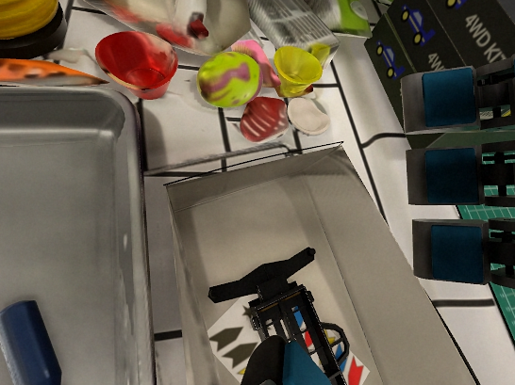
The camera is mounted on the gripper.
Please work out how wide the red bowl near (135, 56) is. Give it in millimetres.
63 mm
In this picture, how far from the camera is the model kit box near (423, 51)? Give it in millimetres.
281 mm
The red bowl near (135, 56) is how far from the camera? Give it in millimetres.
282 mm
